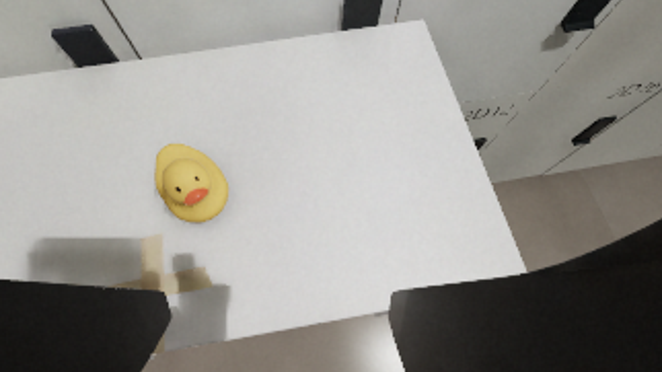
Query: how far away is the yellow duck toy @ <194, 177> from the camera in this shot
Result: The yellow duck toy @ <194, 177> sits about 298 mm away.
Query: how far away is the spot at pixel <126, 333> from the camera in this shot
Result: The spot at pixel <126, 333> sits about 73 mm away.
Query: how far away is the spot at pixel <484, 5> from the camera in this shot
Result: The spot at pixel <484, 5> sits about 526 mm away.
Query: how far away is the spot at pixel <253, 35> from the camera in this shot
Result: The spot at pixel <253, 35> sits about 476 mm away.
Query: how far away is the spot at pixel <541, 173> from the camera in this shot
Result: The spot at pixel <541, 173> sits about 1255 mm away.
